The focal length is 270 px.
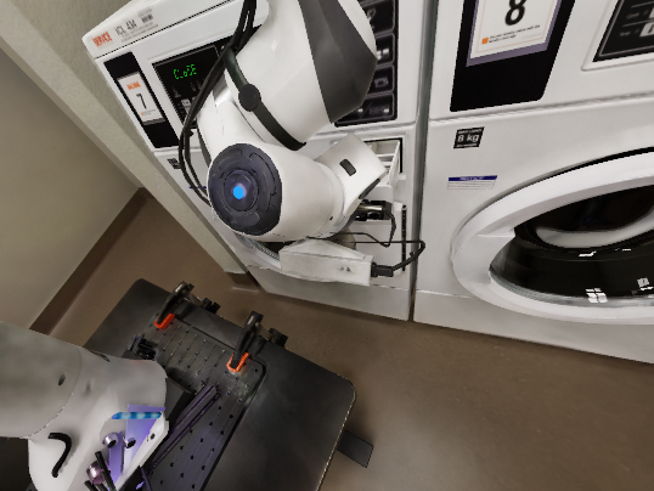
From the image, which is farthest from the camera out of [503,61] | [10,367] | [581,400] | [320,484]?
[581,400]

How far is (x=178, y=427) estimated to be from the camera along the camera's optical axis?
1.172 ft

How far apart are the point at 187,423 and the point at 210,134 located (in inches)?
15.82

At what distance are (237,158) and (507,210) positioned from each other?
20.31 inches

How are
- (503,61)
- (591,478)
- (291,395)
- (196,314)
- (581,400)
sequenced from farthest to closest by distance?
(581,400), (591,478), (196,314), (503,61), (291,395)

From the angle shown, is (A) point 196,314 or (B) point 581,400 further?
(B) point 581,400

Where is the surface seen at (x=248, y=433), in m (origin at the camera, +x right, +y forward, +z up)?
(-0.127, 0.365, -0.288)

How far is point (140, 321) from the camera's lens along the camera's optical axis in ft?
1.754

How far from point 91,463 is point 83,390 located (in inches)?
4.22

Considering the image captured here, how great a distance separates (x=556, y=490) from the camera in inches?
32.07

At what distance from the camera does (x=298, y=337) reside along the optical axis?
1.228 m

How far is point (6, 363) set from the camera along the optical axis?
198 millimetres

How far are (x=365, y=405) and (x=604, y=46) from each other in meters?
1.050

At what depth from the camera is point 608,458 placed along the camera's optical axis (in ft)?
2.789

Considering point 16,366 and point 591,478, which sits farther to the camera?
point 591,478

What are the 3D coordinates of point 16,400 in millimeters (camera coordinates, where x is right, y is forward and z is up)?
(-312, 201, -154)

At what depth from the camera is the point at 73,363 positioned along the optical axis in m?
0.261

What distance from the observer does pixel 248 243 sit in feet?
3.162

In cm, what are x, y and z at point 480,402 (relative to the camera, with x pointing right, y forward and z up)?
(49.0, 97.3, -55.0)

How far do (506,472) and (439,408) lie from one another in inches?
8.75

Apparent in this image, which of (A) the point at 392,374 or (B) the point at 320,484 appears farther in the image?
(A) the point at 392,374

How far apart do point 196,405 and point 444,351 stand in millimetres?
971

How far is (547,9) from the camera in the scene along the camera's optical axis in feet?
1.311
